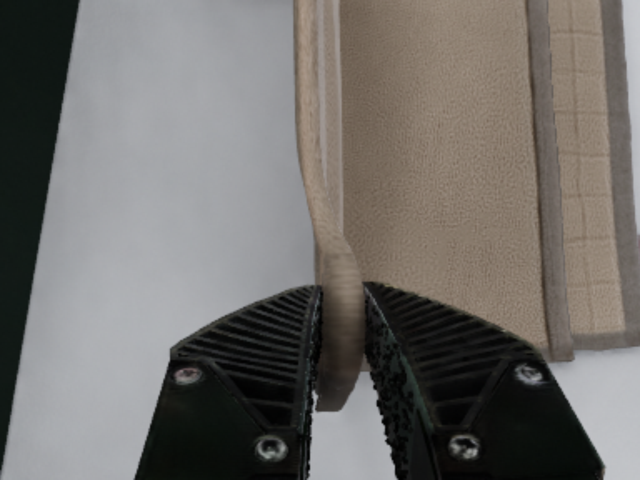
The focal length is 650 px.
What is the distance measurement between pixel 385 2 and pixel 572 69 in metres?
0.138

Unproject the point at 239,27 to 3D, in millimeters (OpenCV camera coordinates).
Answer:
(-51, -135, 411)

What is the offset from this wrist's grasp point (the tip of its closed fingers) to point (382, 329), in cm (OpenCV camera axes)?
(0.8, 0.3, -2.7)

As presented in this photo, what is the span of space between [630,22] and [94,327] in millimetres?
419

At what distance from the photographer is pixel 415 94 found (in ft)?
1.376

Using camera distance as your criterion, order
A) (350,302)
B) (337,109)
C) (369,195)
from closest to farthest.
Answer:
(350,302), (337,109), (369,195)

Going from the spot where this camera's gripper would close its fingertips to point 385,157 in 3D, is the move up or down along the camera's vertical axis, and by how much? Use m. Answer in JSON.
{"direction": "up", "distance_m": 0.068}

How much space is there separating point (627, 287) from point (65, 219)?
361 mm

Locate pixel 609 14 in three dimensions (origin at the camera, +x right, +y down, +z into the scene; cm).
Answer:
(20.3, -15.9, 46.0)

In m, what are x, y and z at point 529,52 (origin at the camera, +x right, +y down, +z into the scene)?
(0.142, -0.127, 0.443)

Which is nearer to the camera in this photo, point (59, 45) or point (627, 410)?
point (627, 410)

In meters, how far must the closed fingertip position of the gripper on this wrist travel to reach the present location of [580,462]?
0.081

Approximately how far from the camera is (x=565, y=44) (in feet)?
1.479

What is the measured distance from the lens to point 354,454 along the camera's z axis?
391 mm

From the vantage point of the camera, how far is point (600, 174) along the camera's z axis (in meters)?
0.443

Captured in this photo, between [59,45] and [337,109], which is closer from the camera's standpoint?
[337,109]

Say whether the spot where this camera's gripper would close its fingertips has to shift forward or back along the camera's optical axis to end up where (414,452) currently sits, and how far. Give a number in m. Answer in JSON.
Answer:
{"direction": "back", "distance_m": 0.056}

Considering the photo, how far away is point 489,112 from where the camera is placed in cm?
43.2

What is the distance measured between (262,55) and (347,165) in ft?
0.296

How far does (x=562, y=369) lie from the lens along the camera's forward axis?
424 mm

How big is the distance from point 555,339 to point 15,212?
2.173ft

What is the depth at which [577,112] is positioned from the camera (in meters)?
0.446

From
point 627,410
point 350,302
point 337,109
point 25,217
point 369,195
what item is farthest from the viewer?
point 25,217

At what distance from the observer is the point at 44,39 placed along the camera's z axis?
83.6cm

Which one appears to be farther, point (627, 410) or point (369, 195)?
point (627, 410)

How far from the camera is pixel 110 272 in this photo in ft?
1.237

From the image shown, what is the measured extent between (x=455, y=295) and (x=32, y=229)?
59.7 cm
